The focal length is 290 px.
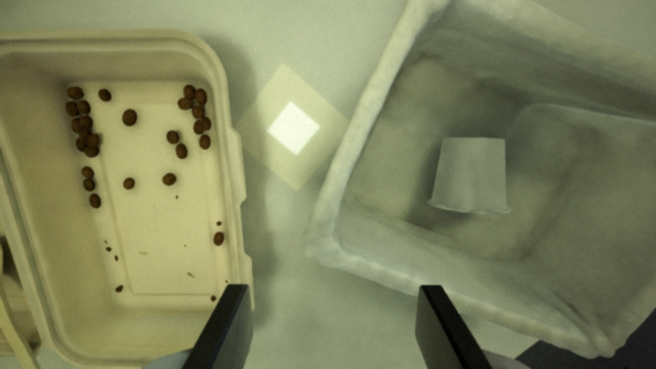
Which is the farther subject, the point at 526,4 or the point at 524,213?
the point at 524,213

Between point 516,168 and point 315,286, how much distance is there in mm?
183

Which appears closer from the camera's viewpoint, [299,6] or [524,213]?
[299,6]

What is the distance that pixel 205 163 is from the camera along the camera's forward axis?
228 millimetres

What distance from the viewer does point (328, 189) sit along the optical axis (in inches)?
5.49

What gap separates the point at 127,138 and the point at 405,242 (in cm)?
21.8

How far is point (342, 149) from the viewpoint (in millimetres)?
135

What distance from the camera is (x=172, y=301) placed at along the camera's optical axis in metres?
0.263

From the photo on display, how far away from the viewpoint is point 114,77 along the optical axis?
0.678 feet

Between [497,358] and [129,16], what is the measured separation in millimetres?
271

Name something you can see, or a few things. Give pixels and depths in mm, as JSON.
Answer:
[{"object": "coffee pod", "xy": [462, 165], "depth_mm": 179}]

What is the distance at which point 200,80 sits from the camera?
8.26 inches

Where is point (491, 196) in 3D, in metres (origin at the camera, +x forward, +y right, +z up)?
(0.175, 0.097, -0.007)

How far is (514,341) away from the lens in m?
0.266

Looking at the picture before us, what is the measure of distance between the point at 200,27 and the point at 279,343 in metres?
0.269

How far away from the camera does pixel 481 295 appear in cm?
16.3

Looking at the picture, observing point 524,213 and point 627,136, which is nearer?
point 627,136

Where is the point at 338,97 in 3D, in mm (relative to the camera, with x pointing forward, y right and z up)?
(213, 8, 63)
